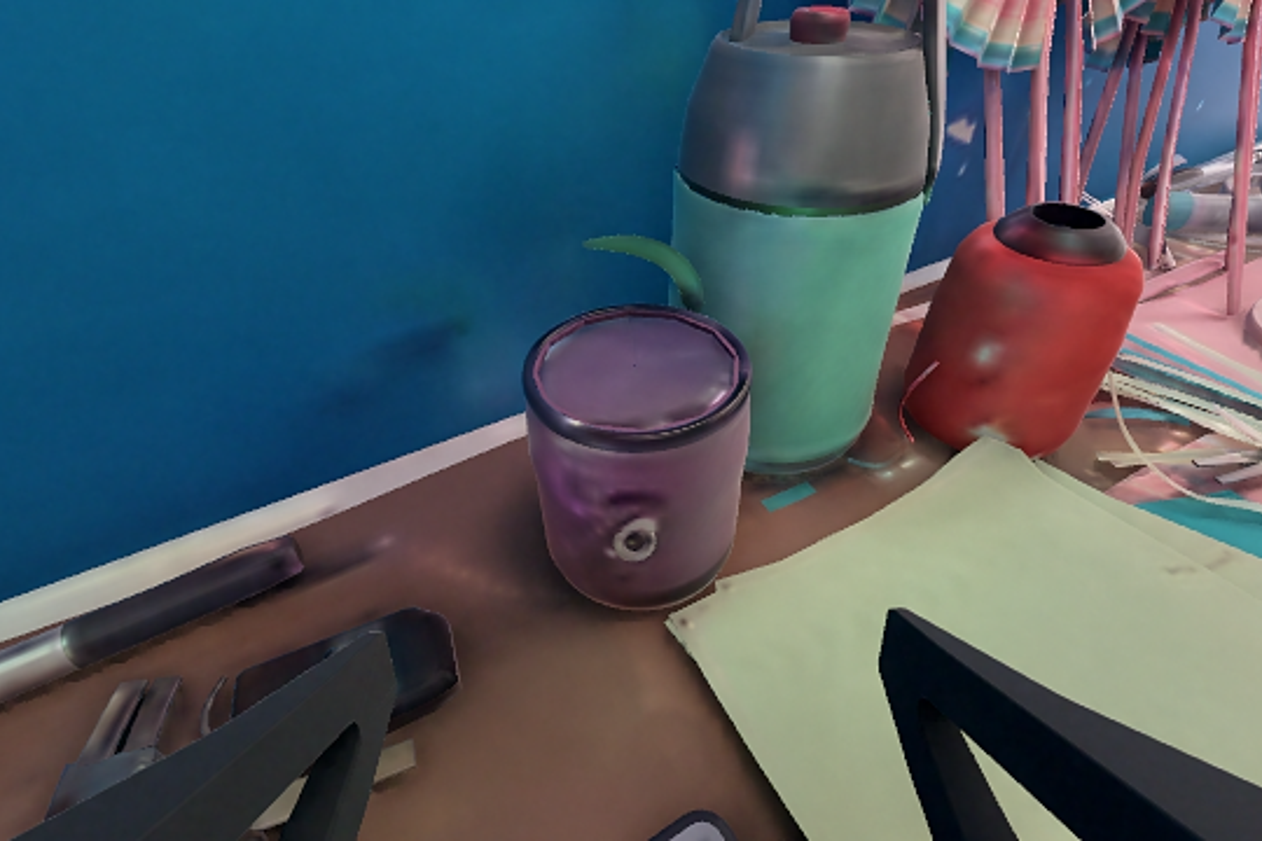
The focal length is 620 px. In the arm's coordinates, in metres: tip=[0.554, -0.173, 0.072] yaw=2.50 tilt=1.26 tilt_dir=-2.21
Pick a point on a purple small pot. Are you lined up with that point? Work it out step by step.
Purple small pot: pixel (655, 505)
Going straight down, the gripper lands at: (642, 811)
Offset right in the image ≈ 0.006 m
Offset up in the image ≈ 0.059 m
Image right, in the arm's axes = (cos(yaw), sin(yaw)) = (cos(2.50), sin(2.50)) = (-0.801, 0.598)
Image up, in the arm's axes = (-sin(yaw), cos(yaw)) = (-0.598, -0.801)
Move = offset right · image right + offset up · image up = 0.006 · (-0.801, 0.598) + 0.059 · (-0.598, -0.801) = (-0.040, -0.044) m
New position = tip + move = (0.554, -0.173) + (-0.040, -0.044) = (0.514, -0.217) m
Distance to move = √((-0.040)² + (-0.044)²) = 0.059 m
Lined up (within 0.02 m)? 0.059 ≥ 0.02, so no
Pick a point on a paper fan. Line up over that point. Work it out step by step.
Paper fan: pixel (1169, 10)
Going straight down, the gripper lands at: (642, 811)
Offset right in the image ≈ 0.260 m
Offset up in the image ≈ 0.288 m
Image right, in the arm's axes = (cos(yaw), sin(yaw)) = (cos(2.50), sin(2.50)) = (-0.801, 0.598)
Image up, in the arm's axes = (-sin(yaw), cos(yaw)) = (-0.598, -0.801)
Move = offset right · image right + offset up · image up = 0.260 · (-0.801, 0.598) + 0.288 · (-0.598, -0.801) = (-0.380, -0.075) m
New position = tip + move = (0.554, -0.173) + (-0.380, -0.075) = (0.174, -0.248) m
Distance to move = √((-0.380)² + (-0.075)²) = 0.387 m
Already lined up (within 0.02 m)? 0.387 ≥ 0.02, so no
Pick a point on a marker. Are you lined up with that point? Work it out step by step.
Marker: pixel (10, 673)
Going straight down, the gripper lands at: (642, 811)
Offset right in the image ≈ -0.194 m
Offset up in the image ≈ 0.037 m
Image right, in the arm's axes = (cos(yaw), sin(yaw)) = (cos(2.50), sin(2.50)) = (-0.801, 0.598)
Image up, in the arm's axes = (-sin(yaw), cos(yaw)) = (-0.598, -0.801)
Move = offset right · image right + offset up · image up = -0.194 · (-0.801, 0.598) + 0.037 · (-0.598, -0.801) = (0.133, -0.146) m
New position = tip + move = (0.554, -0.173) + (0.133, -0.146) = (0.687, -0.319) m
Distance to move = √(0.133² + (-0.146)²) = 0.197 m
Lined up (within 0.02 m)? 0.197 ≥ 0.02, so no
